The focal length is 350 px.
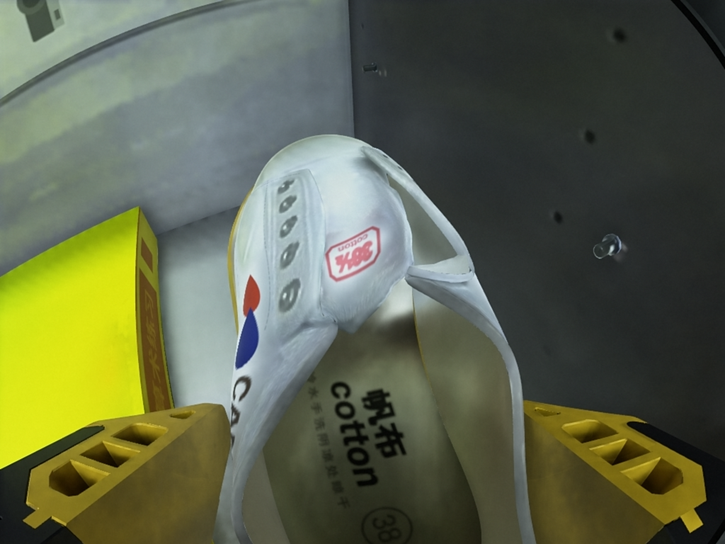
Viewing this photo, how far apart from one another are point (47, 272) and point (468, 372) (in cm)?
27.5

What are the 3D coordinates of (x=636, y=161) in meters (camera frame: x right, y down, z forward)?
(0.073, -0.029, 0.068)

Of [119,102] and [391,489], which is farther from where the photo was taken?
[119,102]

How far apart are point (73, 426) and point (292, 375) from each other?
0.137 meters

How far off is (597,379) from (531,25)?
0.124 metres

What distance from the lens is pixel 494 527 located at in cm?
8.0

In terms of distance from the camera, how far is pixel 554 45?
0.251 feet

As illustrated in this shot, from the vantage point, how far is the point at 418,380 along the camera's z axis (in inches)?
5.25

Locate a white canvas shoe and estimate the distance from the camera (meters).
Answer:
(392, 338), 0.145 meters

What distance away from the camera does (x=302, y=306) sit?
0.295 feet

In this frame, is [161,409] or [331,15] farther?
[331,15]

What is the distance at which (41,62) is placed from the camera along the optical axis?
0.386 feet

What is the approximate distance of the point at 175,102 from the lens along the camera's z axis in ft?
0.623

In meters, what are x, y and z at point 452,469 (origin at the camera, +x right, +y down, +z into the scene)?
(0.033, 0.073, 0.110)

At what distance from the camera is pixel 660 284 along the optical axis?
7.2cm

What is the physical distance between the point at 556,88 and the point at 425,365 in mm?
114

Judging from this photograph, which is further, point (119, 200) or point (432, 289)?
point (119, 200)

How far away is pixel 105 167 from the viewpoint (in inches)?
7.67
